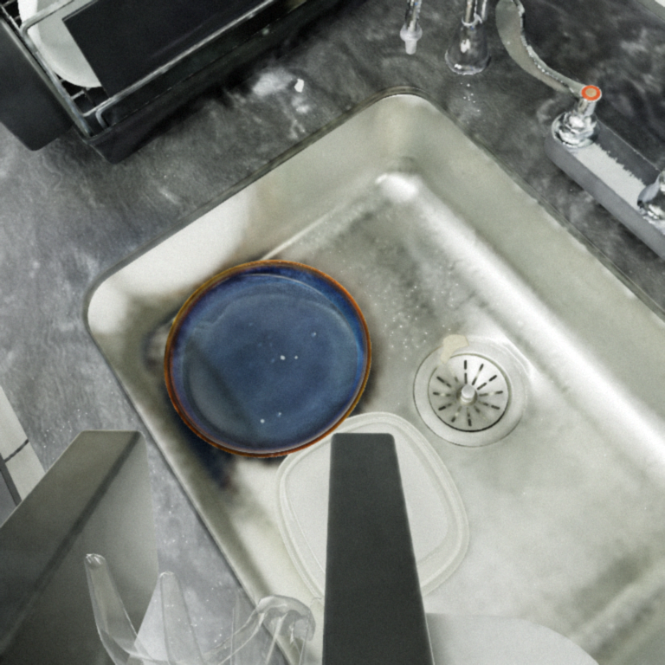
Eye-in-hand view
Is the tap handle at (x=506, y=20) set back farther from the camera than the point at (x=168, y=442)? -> no
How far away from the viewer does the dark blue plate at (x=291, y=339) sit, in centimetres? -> 66.5 centimetres
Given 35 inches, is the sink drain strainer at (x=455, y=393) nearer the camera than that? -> yes
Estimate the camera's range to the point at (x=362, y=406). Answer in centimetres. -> 65.3 centimetres
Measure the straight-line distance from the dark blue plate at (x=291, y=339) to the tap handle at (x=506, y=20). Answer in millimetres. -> 359 millimetres
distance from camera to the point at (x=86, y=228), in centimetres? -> 59.2 centimetres
